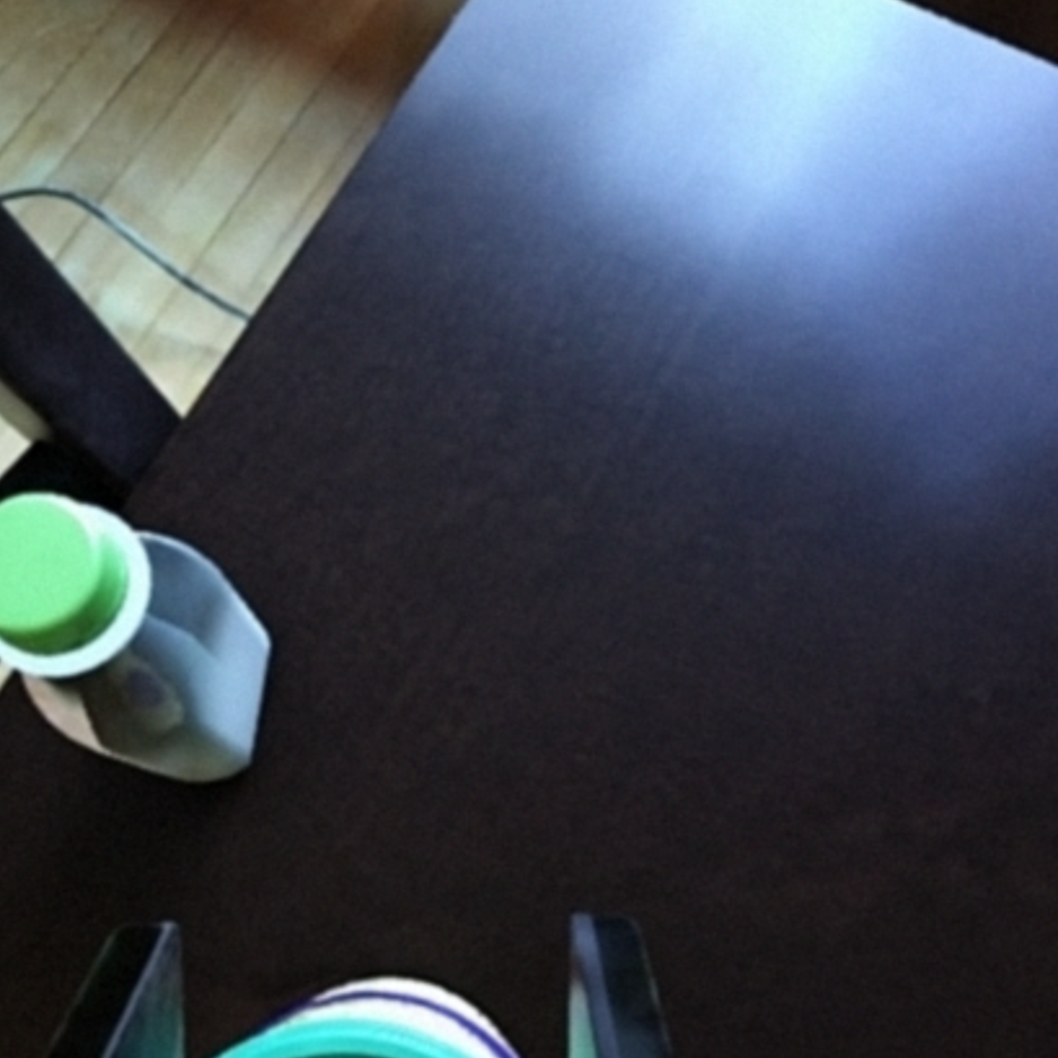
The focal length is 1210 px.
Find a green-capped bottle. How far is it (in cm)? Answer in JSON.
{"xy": [40, 572], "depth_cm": 20.3}
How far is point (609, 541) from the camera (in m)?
0.37
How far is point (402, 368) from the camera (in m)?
0.39
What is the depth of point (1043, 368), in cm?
39.6
